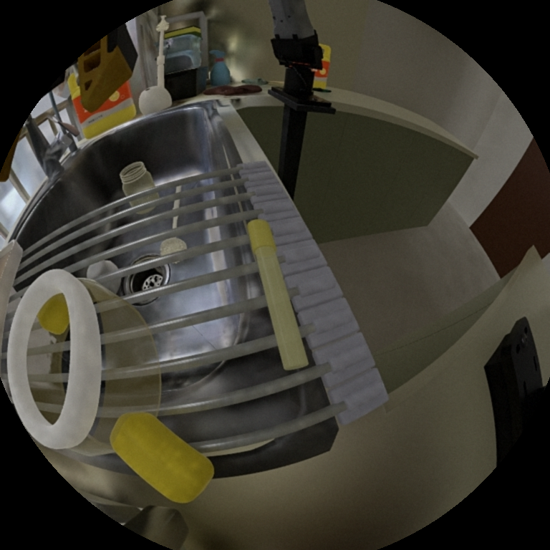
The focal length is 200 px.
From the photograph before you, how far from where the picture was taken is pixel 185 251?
0.348 ft

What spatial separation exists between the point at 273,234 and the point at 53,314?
0.459ft

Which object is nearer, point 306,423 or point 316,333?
point 306,423

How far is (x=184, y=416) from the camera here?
7.2 cm

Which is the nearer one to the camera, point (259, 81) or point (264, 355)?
point (264, 355)

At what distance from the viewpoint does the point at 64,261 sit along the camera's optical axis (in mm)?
239

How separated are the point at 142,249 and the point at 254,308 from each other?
0.38 meters

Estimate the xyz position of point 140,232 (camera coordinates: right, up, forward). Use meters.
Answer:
(-0.302, 0.095, 0.376)

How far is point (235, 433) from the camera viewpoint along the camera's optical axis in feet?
0.23

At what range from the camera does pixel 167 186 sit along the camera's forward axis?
14.0cm

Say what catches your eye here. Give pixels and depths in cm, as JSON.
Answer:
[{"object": "pale yellow tube", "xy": [298, 359], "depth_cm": 7.5}, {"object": "white rounded utensil", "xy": [150, 101], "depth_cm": 29.0}, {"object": "white-rimmed container", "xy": [52, 309], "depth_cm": 6.0}]

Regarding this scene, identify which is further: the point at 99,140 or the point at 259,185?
the point at 99,140

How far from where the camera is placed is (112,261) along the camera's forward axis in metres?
0.33

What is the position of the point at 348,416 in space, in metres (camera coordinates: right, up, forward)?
(0.032, -0.062, 0.070)

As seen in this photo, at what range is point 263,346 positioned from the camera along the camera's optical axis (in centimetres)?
8.4

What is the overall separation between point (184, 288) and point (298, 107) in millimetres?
358

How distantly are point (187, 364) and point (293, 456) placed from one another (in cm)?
6.2

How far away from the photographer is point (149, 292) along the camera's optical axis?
92 mm
